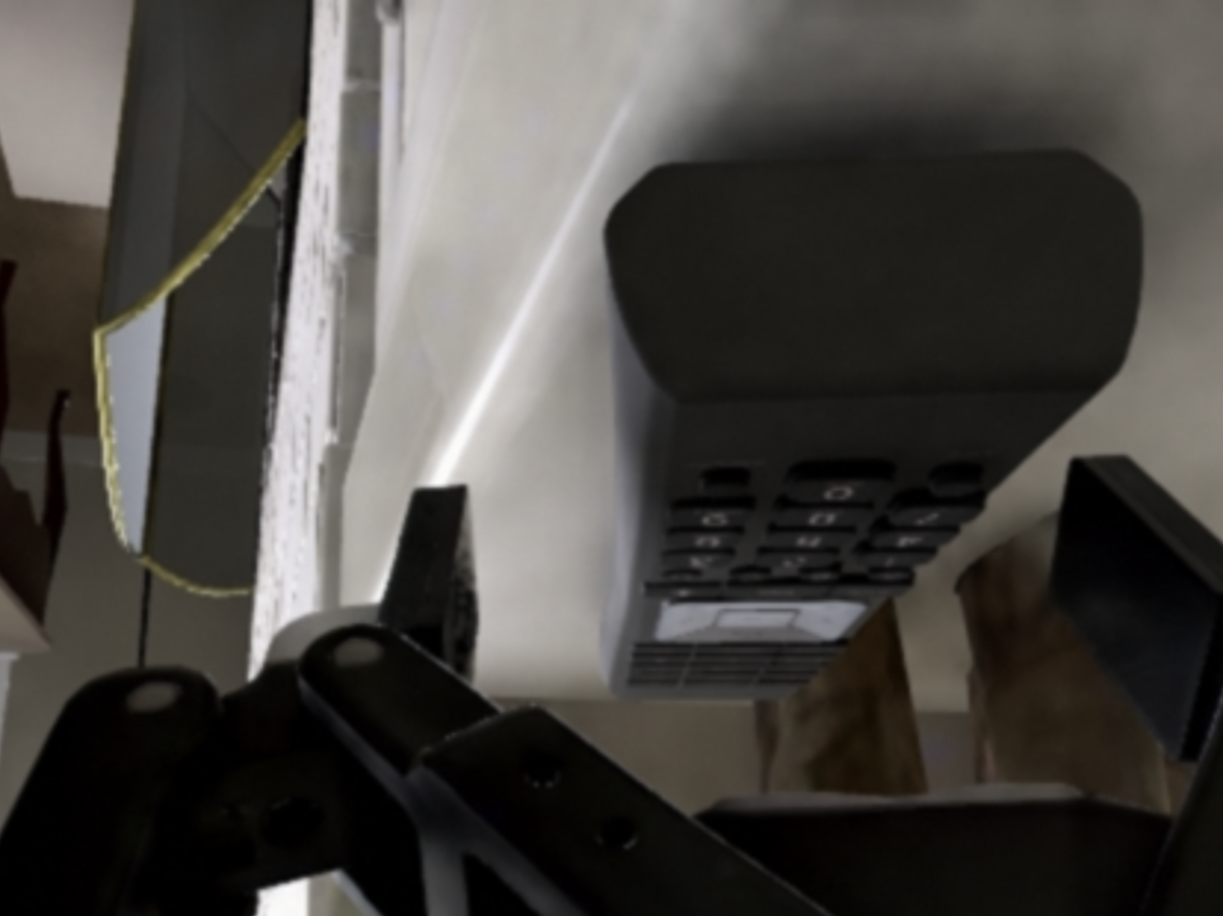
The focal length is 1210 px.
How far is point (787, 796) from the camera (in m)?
0.100
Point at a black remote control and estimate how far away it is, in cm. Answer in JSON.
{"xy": [796, 500], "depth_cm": 14.1}
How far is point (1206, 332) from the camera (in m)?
0.171
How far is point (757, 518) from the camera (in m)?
0.150
